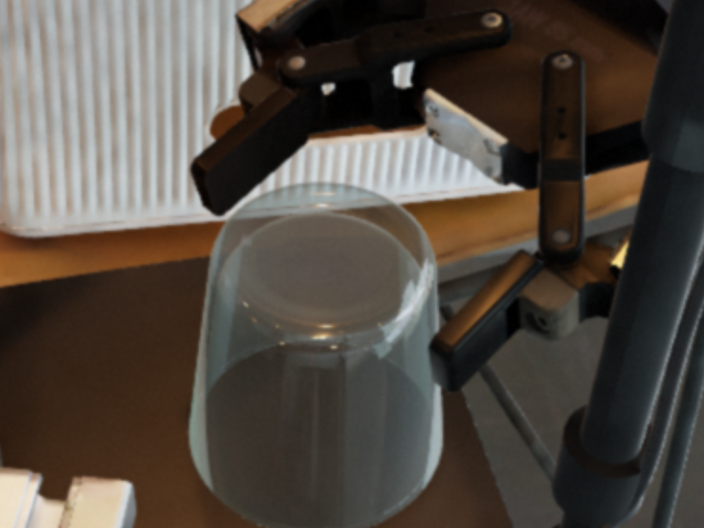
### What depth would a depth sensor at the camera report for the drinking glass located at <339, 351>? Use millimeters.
379 millimeters

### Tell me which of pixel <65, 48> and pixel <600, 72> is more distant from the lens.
Pixel <65, 48>

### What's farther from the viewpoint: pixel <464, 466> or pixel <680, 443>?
Pixel <680, 443>

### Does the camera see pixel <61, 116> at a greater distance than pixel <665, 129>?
Yes

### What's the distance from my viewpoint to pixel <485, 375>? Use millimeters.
1149 millimeters

